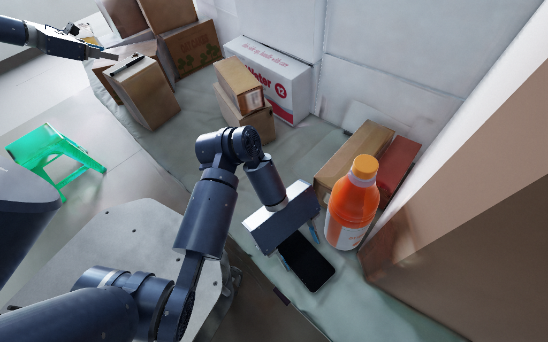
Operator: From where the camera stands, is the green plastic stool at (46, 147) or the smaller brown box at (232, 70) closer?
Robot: the smaller brown box
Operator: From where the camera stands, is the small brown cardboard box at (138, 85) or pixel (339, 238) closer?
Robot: pixel (339, 238)
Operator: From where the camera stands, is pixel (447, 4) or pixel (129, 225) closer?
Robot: pixel (447, 4)
